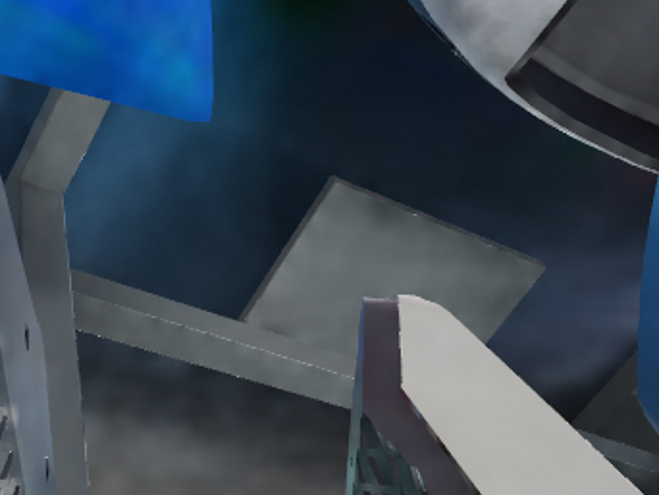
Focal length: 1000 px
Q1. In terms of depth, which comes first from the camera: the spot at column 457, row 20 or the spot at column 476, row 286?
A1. The spot at column 457, row 20 is closer.

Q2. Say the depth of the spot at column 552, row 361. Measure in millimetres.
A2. About 1236 millimetres from the camera.

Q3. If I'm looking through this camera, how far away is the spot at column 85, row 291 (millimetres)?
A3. Looks like 812 millimetres.

